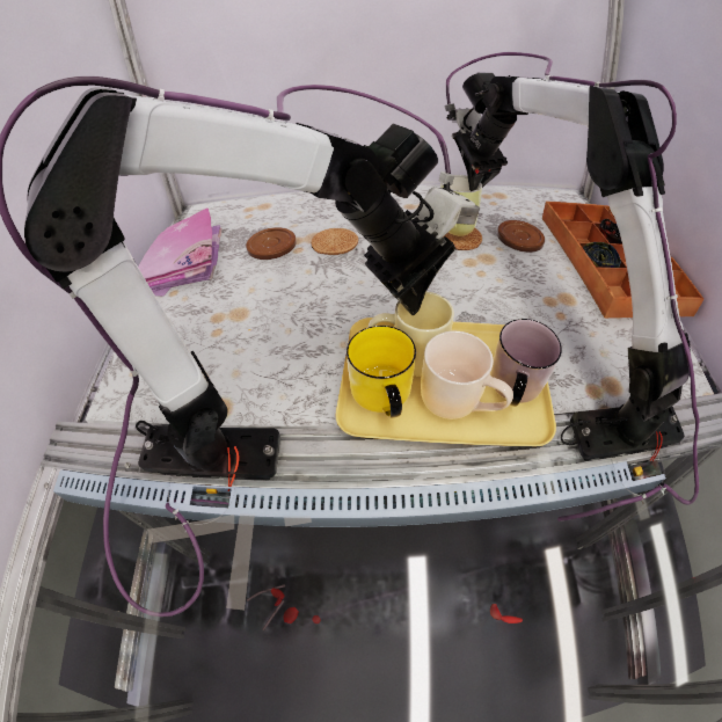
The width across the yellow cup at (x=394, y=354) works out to 0.08 meters.
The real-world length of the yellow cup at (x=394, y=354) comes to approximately 0.12 meters.
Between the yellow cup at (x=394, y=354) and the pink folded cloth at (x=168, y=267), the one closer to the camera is the yellow cup.
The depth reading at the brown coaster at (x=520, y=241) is 0.77 meters.
